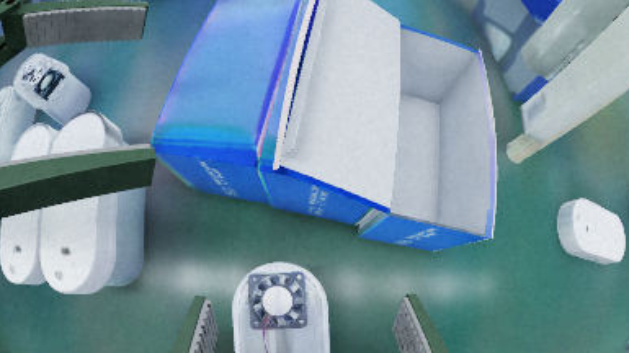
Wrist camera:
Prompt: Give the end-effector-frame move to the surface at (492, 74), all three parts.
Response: Right by 28.2 cm, up by 13.9 cm and forward by 26.1 cm.

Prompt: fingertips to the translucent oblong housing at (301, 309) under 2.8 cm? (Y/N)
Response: N.

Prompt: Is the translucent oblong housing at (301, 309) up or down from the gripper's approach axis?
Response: Down.

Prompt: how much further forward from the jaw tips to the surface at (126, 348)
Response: Approx. 6.0 cm.

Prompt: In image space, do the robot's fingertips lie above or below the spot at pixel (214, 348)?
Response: Above.

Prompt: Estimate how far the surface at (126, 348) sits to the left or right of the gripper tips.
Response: Left by 17.9 cm.

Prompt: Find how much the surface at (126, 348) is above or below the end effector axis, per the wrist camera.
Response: Down by 14.3 cm.

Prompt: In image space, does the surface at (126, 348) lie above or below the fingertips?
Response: Below.

